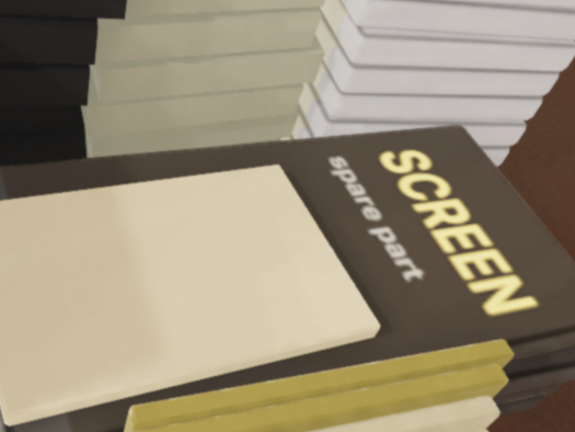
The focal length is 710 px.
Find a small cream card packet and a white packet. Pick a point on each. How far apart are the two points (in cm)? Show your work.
Small cream card packet: pixel (85, 281), depth ≈ 16.1 cm
White packet: pixel (544, 57), depth ≈ 24.2 cm
Difference across the image ≈ 16.3 cm
Depth difference = 24.2 - 16.1 = 8.1 cm
Total distance = √(difference across the image² + depth difference²) = √(16.3² + 8.1²) = 18.2 cm
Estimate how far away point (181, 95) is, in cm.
22.2
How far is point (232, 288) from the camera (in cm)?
16.8
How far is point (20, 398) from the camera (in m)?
0.140
